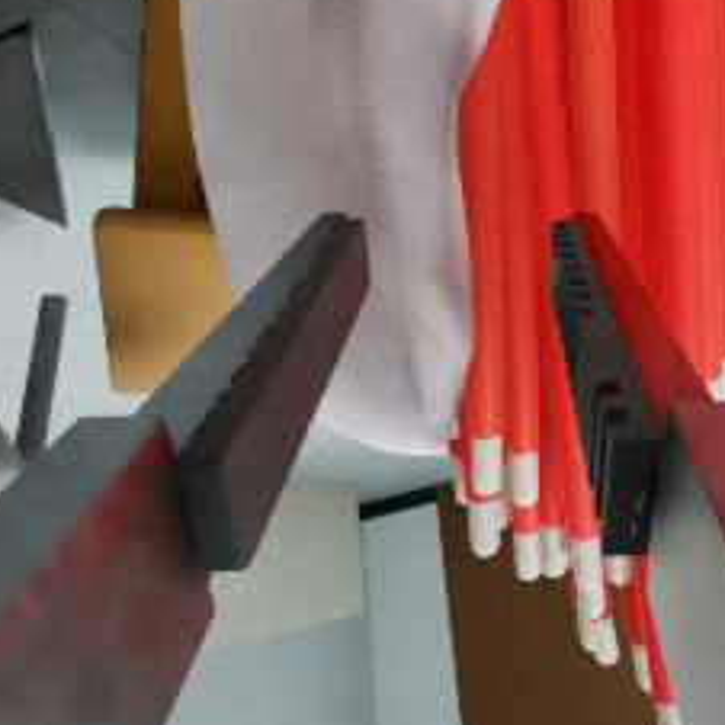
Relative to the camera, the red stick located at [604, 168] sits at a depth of 4.5 inches.
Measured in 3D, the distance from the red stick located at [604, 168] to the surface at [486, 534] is 3.7 inches.
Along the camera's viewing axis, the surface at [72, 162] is 27.0 inches out.
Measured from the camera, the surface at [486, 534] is 6.2 inches away.
